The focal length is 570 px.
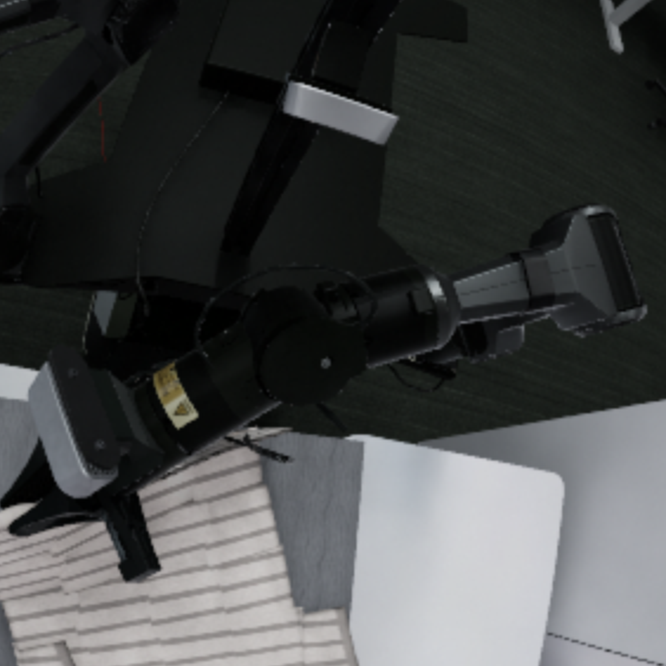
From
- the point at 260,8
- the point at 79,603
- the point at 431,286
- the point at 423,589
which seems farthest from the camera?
the point at 260,8

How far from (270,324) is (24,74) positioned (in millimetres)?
1739

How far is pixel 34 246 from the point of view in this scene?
669 millimetres

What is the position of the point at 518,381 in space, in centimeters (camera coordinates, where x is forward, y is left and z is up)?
(182.4, -61.7, -14.7)

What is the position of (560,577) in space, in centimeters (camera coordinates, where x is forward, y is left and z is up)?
(87.3, -40.6, -41.2)

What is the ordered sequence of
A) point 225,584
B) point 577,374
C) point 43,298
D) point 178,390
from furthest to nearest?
point 577,374
point 43,298
point 225,584
point 178,390

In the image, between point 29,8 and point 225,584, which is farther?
point 225,584

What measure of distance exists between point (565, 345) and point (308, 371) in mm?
1826

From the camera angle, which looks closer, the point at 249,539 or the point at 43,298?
the point at 249,539

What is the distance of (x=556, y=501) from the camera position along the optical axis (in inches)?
34.97

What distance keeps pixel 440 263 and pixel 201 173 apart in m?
1.182

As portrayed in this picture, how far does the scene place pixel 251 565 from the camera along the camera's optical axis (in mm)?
596

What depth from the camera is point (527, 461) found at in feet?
3.567

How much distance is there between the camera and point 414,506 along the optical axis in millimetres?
796

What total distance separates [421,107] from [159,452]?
1.958 m

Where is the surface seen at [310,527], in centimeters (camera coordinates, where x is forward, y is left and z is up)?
(63.5, 2.6, -22.7)

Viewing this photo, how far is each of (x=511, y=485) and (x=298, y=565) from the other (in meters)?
0.412

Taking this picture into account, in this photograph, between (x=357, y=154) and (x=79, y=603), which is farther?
(x=357, y=154)

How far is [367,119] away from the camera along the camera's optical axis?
1.160 ft

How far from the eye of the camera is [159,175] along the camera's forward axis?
751mm

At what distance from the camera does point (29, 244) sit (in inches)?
25.87

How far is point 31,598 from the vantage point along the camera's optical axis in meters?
0.491

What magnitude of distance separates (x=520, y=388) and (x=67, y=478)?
174.9 cm
